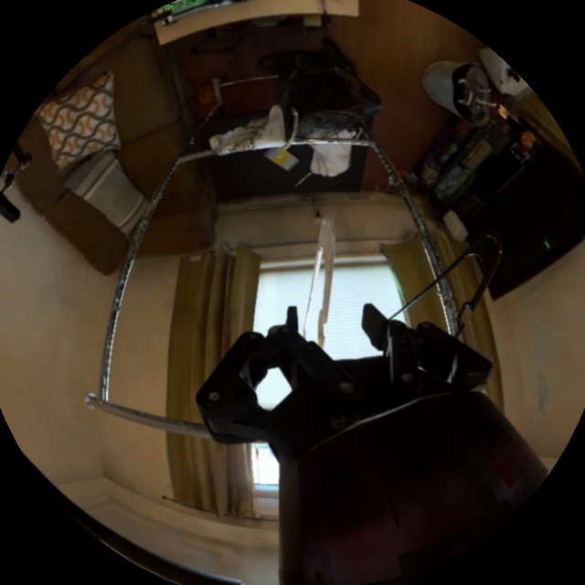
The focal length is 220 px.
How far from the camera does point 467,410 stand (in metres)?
0.031

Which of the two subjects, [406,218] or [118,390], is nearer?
[118,390]

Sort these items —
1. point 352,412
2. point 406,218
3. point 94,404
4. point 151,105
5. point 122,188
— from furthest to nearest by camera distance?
point 406,218, point 122,188, point 151,105, point 94,404, point 352,412

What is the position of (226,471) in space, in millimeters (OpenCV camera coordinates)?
(-353, 952, 840)

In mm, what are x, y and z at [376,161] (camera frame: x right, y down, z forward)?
(680, -1067, 1448)

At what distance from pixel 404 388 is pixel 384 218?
184.6cm

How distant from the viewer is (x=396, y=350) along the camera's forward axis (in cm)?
9.0

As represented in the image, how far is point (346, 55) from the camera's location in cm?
68.5

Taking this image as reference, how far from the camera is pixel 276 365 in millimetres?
118

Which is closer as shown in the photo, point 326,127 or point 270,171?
point 326,127

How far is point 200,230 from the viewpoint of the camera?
128.6cm

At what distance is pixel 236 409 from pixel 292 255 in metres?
1.427

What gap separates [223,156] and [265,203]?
0.776 m

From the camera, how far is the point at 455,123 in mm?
961

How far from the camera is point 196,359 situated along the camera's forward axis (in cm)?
105.9

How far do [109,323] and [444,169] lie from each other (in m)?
2.029

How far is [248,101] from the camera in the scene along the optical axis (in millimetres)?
1003

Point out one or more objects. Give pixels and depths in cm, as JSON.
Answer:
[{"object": "white floral cloth", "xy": [272, 135], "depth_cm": 57.7}, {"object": "dark hanger", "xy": [489, 257], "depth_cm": 18.8}, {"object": "white hanger", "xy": [322, 246], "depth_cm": 20.9}, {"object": "grey striped pillow", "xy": [112, 200], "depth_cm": 90.4}, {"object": "dark cloth", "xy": [319, 89], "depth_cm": 70.7}, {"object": "clothes rack", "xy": [121, 410], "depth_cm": 27.0}]
